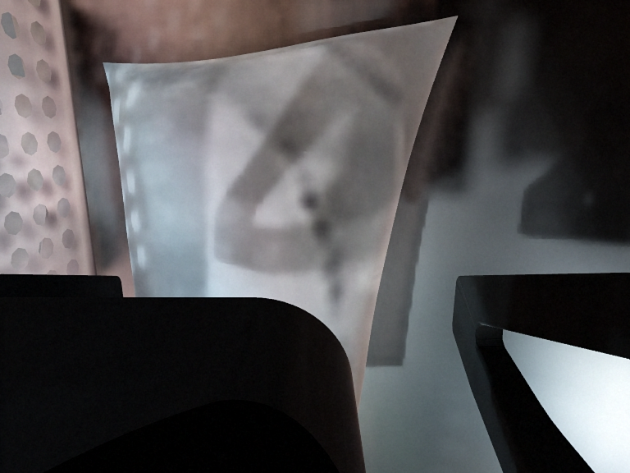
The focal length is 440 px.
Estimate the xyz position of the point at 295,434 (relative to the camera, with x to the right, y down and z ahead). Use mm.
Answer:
(-1, 13, 28)

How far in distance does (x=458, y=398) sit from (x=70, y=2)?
0.647 feet

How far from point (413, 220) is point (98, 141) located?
0.123 metres

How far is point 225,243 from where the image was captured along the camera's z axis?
4.89 inches

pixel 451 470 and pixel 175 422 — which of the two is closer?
pixel 175 422

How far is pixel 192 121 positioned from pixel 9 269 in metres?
0.075

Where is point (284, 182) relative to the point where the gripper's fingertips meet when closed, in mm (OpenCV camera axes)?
(-2, -30, 9)

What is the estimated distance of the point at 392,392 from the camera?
16.0 cm

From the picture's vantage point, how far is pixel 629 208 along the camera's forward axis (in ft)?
0.406

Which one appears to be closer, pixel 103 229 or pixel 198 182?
pixel 198 182

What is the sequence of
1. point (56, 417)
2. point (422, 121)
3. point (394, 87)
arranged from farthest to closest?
point (422, 121) → point (394, 87) → point (56, 417)

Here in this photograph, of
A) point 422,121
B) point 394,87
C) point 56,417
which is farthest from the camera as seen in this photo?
point 422,121

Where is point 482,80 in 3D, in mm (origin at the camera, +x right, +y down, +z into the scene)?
(48, -45, 126)

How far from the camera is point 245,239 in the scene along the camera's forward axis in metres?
0.121

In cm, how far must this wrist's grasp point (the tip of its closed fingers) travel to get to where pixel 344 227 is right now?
2.5

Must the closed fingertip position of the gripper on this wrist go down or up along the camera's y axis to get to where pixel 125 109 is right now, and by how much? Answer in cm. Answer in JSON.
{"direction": "up", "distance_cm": 5.3}

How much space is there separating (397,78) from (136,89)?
74 millimetres

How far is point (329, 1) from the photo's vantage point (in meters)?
0.133

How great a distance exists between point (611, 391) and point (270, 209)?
120 mm

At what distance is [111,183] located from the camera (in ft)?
0.569

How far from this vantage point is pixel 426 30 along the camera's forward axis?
0.112 metres

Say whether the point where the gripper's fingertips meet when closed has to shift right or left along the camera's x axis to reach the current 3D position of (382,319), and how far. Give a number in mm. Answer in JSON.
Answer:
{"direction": "right", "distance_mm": 30}

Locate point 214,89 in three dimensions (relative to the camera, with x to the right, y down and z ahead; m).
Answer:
(-0.027, -0.040, 0.120)

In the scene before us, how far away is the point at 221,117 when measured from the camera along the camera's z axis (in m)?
0.119

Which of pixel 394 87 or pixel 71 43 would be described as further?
pixel 71 43

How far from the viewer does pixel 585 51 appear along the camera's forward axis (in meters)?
0.118
